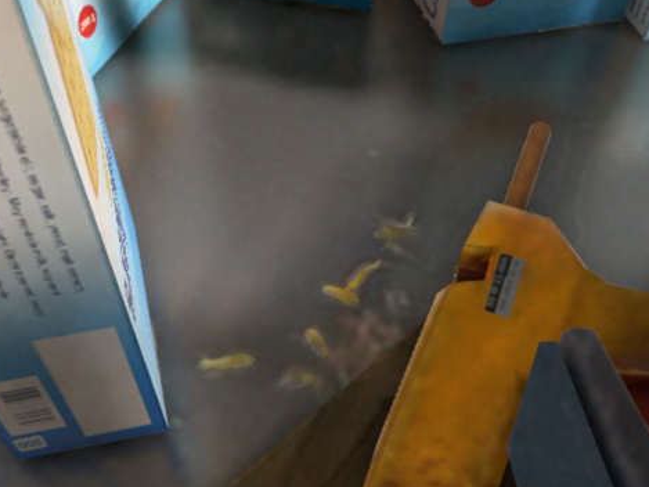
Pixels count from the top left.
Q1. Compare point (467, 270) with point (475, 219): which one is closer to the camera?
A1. point (467, 270)

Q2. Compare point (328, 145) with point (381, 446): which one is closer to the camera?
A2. point (381, 446)

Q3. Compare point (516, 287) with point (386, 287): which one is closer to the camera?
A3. point (516, 287)

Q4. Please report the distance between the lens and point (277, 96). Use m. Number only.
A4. 0.408

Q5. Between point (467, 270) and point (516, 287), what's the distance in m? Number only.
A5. 0.023

